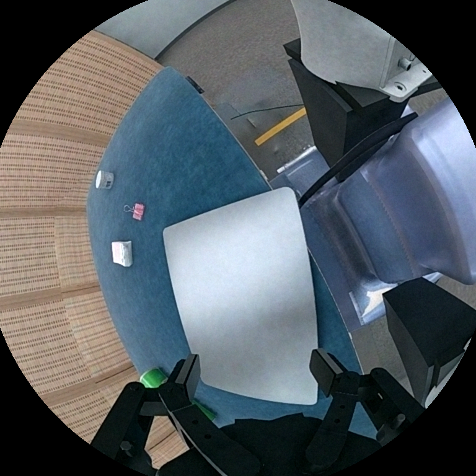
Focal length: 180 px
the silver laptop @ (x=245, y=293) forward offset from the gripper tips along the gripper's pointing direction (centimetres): 8
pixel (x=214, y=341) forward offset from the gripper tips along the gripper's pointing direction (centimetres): 12
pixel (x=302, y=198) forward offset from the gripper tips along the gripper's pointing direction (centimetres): 23
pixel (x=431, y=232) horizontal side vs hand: right
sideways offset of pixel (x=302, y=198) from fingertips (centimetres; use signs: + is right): +13
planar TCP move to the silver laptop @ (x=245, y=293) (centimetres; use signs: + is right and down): [-1, -3]
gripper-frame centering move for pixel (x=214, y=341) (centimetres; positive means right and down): [-5, +5]
